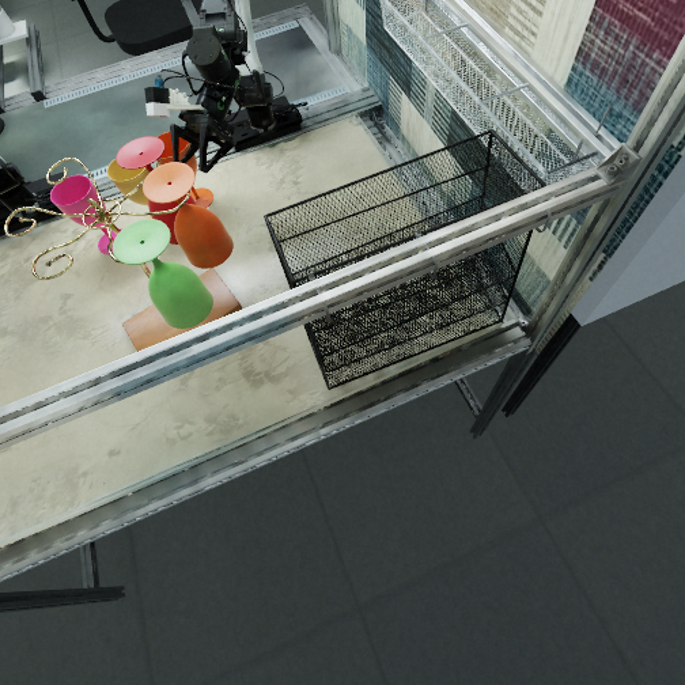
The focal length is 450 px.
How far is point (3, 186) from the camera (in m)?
0.99
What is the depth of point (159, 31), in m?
2.04
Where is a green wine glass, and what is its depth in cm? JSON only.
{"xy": [184, 303], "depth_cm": 67.0}
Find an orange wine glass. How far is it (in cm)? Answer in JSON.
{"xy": [200, 239], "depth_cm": 71.5}
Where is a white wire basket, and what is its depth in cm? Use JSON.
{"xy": [428, 71], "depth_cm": 70.6}
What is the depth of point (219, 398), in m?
0.84
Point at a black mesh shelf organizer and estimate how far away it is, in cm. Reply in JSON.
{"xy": [329, 386], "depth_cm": 73.2}
